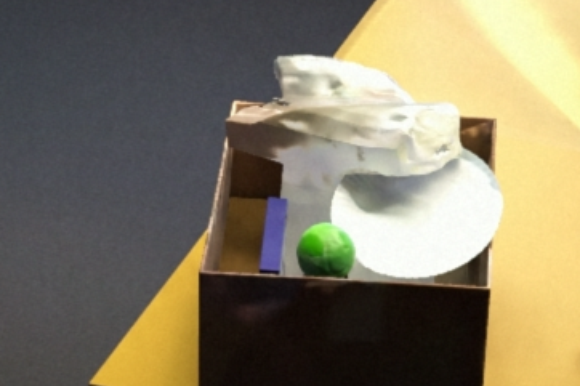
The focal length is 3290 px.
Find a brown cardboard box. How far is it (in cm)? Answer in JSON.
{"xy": [279, 385], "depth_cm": 434.8}
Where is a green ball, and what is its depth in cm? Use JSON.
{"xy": [330, 249], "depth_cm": 429.4}
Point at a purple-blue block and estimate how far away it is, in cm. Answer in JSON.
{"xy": [269, 245], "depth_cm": 433.4}
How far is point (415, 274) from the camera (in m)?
4.32
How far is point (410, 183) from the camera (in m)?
4.43
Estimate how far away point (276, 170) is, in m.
4.72
